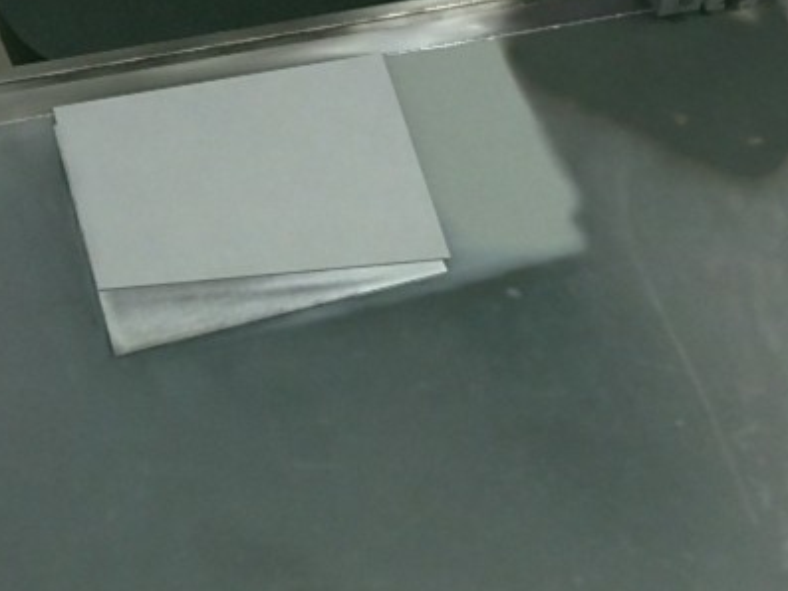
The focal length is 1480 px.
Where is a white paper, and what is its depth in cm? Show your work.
Location: (155, 187)
Edges: (83, 233), (414, 149)
Size in the image = √((414 − 83)² + (233 − 149)²) = 341 px
Physical size ≈ 16.2 cm
Depth = focal length × physical size / size in the image = 1480 × 16.2 / 341 = 70.3 cm
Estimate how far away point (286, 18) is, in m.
1.18
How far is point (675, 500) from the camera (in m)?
0.59
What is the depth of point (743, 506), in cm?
58.7
